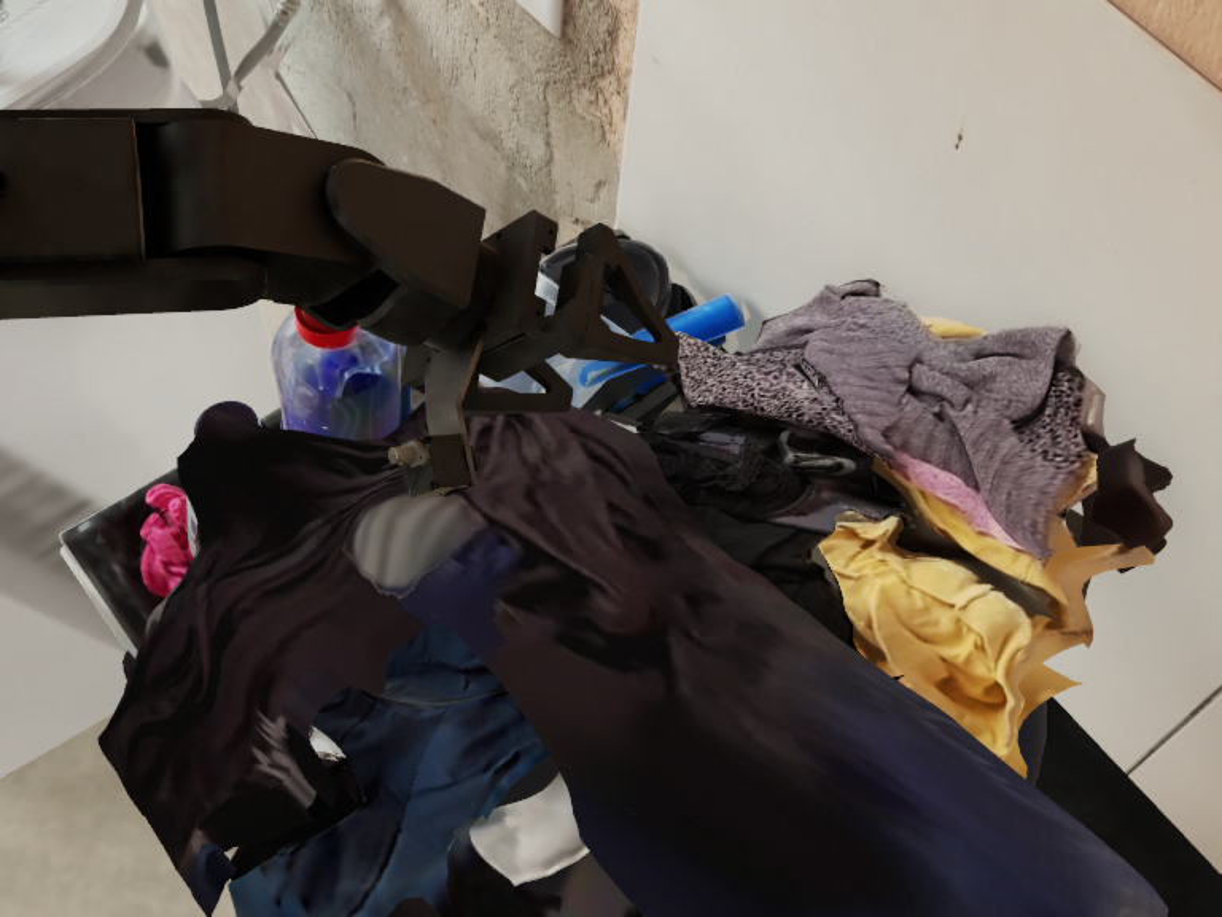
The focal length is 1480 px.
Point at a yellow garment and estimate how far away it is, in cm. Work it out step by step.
Position in the image: (944, 610)
Opposite edges: (841, 514), (1064, 649)
Apparent size = √((1064 - 841)² + (649 - 514)²) = 261 px
Real size ≈ 14.6 cm
Depth = focal length · real size / apparent size = 1480 · 14.6 / 261 = 82.8 cm
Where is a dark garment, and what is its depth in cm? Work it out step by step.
Position in the image: (618, 550)
Opposite edges: (572, 792), (773, 584)
Apparent size = √((773 - 572)² + (792 - 584)²) = 289 px
Real size ≈ 15.3 cm
Depth = focal length · real size / apparent size = 1480 · 15.3 / 289 = 78.4 cm
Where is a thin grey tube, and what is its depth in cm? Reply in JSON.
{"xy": [277, 31], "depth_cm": 140.0}
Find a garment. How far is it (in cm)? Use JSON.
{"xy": [393, 548], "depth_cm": 82.0}
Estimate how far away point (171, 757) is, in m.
0.867
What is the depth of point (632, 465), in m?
0.834
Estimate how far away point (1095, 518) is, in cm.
81.9
